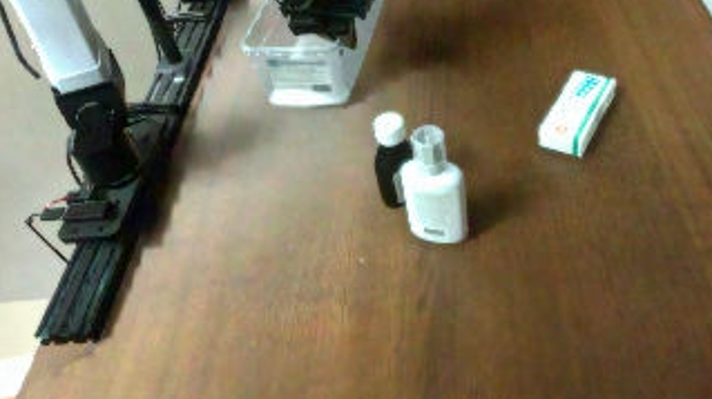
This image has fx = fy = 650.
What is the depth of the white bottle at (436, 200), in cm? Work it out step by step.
Real span ~ 6.2 cm
Endpoints: (406, 203), (466, 199)
Span in pixels = sqrt((466 - 406)**2 + (203 - 199)**2) = 60 px
Depth = focal length * real span / span in pixels = 650 * 6.2 / 60 = 67.2 cm
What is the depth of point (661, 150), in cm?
73.3
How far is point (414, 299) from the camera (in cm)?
63.4
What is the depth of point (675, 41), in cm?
87.4
